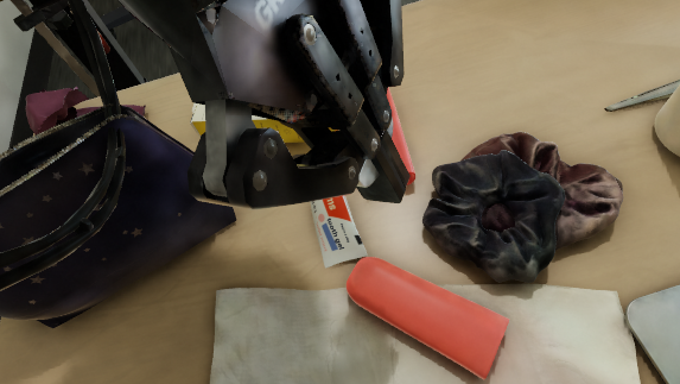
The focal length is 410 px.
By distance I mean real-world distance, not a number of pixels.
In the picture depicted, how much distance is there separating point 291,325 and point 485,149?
0.20 m

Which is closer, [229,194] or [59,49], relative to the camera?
[229,194]

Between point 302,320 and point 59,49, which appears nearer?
point 302,320

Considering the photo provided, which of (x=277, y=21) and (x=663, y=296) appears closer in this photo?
(x=277, y=21)

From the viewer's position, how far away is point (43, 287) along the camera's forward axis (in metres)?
0.27

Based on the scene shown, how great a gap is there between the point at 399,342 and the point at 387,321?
17 millimetres

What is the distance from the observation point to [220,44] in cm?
10.3

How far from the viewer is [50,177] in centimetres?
23.3

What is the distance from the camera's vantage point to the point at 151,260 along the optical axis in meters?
0.31

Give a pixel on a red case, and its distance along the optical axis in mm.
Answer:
(447, 329), 261 mm

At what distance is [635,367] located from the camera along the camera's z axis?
0.25m

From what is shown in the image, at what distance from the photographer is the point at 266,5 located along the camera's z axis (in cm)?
11.4

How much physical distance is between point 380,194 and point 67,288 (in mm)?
245

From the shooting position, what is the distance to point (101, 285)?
0.30 meters

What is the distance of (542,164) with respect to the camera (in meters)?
0.32

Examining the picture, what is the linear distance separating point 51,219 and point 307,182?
0.21 m

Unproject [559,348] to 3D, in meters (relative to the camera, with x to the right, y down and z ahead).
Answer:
(0.139, 0.101, 0.266)

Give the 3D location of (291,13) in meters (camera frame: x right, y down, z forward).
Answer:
(-0.015, -0.052, 0.122)
